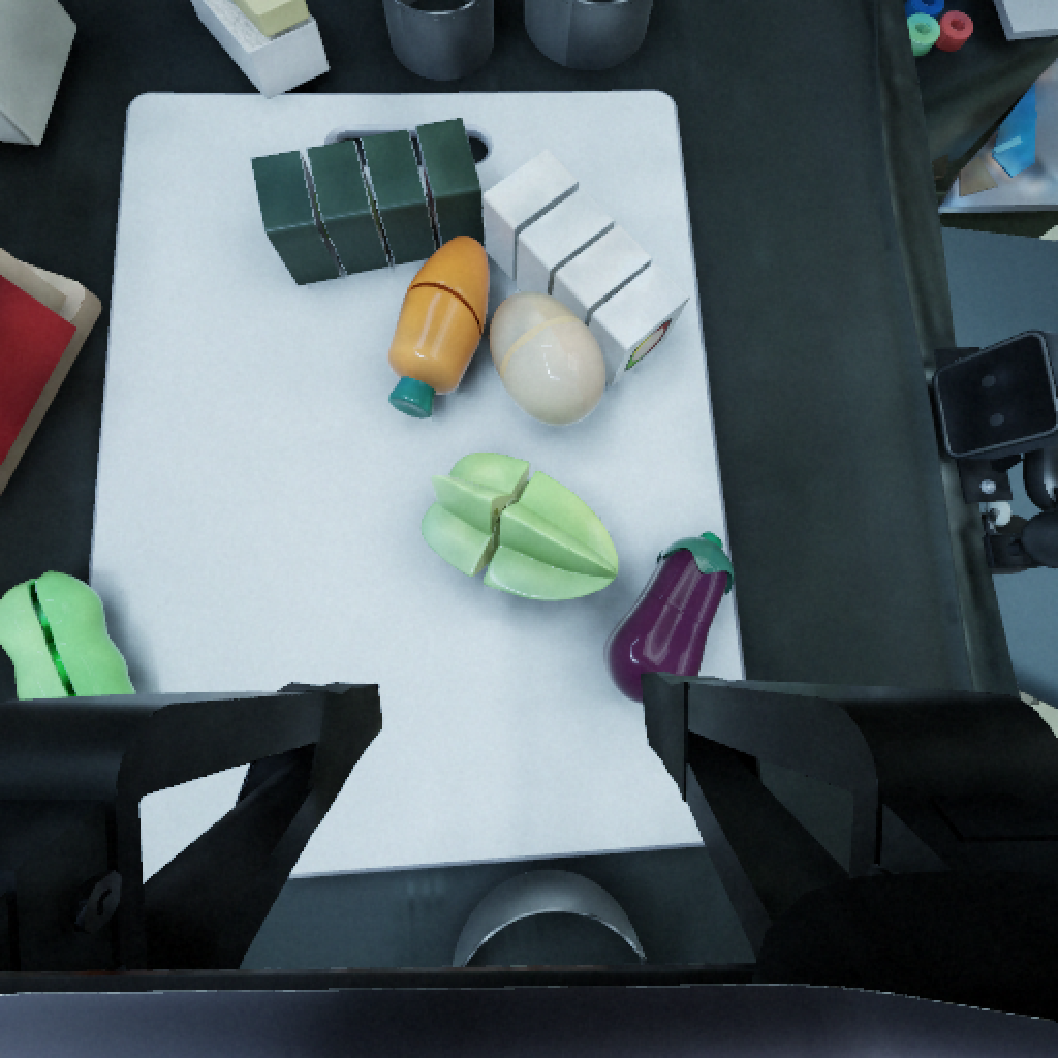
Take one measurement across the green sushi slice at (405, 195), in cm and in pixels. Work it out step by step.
True size ≈ 2.0 cm
Edges: (376, 202), (423, 191)
Apparent size = √((423 − 376)² + (202 − 191)²) = 48 px
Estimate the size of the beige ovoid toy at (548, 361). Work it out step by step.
True size ≈ 4.1 cm
Edges: (528, 330), (585, 417)
Apparent size = √((585 − 528)² + (417 − 330)²) = 104 px
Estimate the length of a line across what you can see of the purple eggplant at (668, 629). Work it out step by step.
True size ≈ 7.3 cm
Edges: (626, 698), (722, 543)
Apparent size = √((722 − 626)² + (698 − 543)²) = 182 px
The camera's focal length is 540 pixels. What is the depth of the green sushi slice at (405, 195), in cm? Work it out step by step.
Depth = focal length × true size / apparent size = 540 × 2.0 / 48 = 22.5 cm
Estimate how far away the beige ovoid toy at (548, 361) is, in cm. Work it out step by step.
Depth = focal length × true size / apparent size = 540 × 4.1 / 104 = 21.3 cm
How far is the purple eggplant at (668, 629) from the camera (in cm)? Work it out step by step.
Depth = focal length × true size / apparent size = 540 × 7.3 / 182 = 21.7 cm
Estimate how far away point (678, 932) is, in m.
0.224
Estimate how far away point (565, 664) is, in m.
0.232
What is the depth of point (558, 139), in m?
0.277
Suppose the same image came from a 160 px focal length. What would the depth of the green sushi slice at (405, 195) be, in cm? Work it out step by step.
Depth = focal length × true size / apparent size = 160 × 2.0 / 48 = 6.7 cm
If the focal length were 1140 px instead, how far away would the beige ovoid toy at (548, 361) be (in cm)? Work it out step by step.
Depth = focal length × true size / apparent size = 1140 × 4.1 / 104 = 44.9 cm
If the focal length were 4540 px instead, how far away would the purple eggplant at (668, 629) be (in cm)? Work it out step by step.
Depth = focal length × true size / apparent size = 4540 × 7.3 / 182 = 182.1 cm
